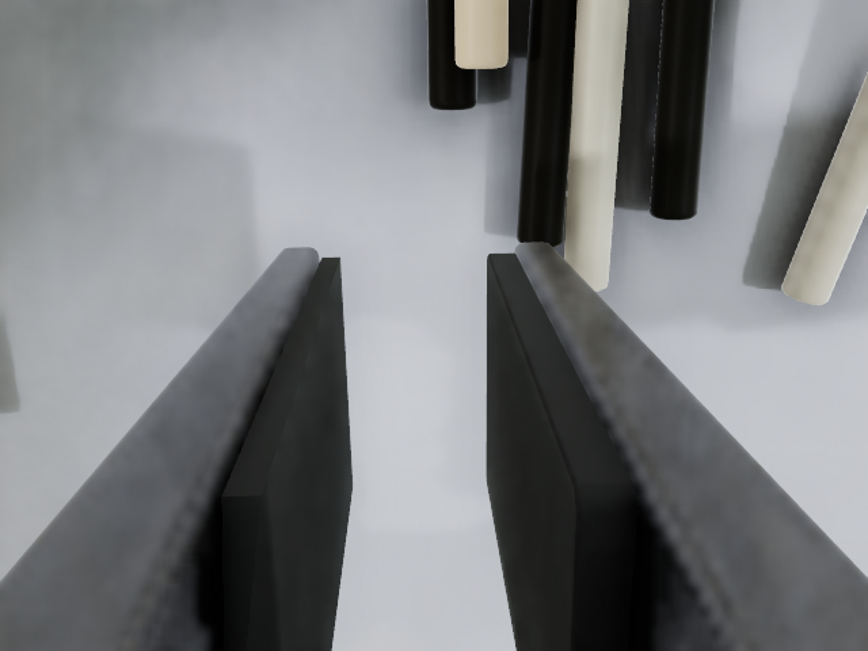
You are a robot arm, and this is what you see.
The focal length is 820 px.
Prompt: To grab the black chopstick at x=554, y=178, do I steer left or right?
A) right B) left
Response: A) right

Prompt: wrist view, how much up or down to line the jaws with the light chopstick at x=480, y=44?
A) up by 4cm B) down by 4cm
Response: A) up by 4cm

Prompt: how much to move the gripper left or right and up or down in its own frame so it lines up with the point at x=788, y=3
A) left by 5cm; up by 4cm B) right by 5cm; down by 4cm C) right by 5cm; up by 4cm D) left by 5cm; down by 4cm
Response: C) right by 5cm; up by 4cm

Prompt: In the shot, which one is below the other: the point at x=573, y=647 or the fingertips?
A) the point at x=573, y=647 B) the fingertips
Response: A) the point at x=573, y=647

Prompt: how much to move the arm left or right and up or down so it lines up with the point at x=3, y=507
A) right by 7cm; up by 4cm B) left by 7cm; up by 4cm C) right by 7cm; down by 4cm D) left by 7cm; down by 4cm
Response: D) left by 7cm; down by 4cm

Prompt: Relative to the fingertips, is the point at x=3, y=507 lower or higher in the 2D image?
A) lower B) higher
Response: A) lower

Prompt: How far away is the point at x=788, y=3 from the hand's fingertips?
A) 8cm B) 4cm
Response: A) 8cm

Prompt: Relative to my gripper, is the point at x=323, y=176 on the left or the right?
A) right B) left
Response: B) left

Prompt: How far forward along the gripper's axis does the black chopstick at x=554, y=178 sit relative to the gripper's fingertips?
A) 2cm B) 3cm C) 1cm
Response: B) 3cm

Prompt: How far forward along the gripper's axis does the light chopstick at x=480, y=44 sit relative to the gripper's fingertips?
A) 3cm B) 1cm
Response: A) 3cm

